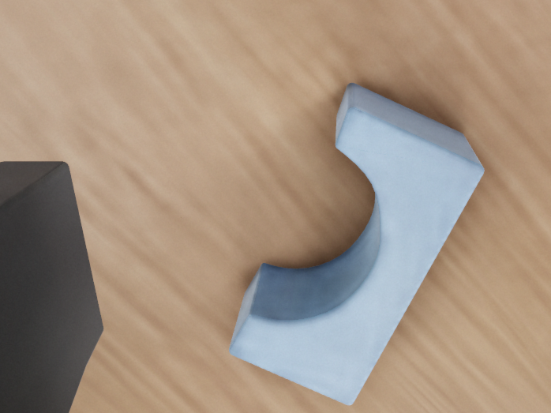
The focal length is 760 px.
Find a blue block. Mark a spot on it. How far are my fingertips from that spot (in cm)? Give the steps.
Where the fingertips would meet: pixel (330, 262), depth ≈ 7.9 cm
Blue block: pixel (326, 339), depth ≈ 16.5 cm
Forward = object depth - fingertip depth = 16.5 - 7.9 = 8.6 cm
Right of the fingertips ≈ -0.4 cm
Down from the fingertips ≈ 2.5 cm
Total distance = √(forward² + right² + down²) = √(8.6² + (-0.4)² + 2.5²) = 9.0 cm
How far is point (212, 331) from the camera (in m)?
0.196
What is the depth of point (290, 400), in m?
0.202
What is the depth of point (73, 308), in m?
0.076
